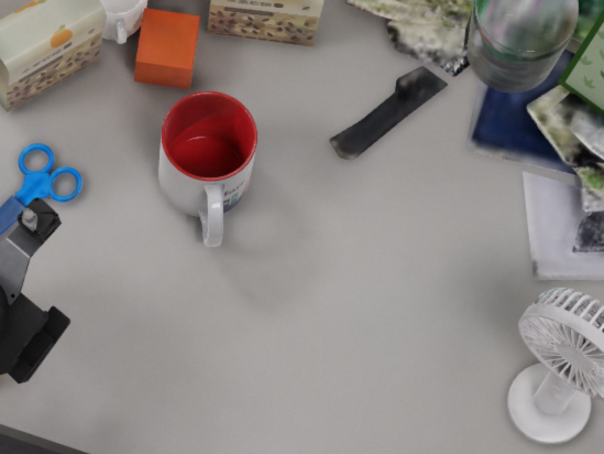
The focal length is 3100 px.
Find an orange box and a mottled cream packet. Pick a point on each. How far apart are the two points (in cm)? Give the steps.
Orange box: pixel (175, 54), depth ≈ 272.0 cm
Mottled cream packet: pixel (539, 112), depth ≈ 274.4 cm
Gap in the image plane ≈ 32.6 cm
Depth gap = 274.4 - 272.0 = 2.4 cm
Straight-line distance = √(gap in the image plane² + depth gap²) = √(32.6² + 2.4²) = 32.7 cm
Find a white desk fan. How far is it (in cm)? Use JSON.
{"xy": [564, 313], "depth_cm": 248.3}
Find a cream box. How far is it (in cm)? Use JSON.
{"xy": [45, 43], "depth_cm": 264.8}
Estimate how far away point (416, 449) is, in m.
2.659
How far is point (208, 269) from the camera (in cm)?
270.6
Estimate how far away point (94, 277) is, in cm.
269.9
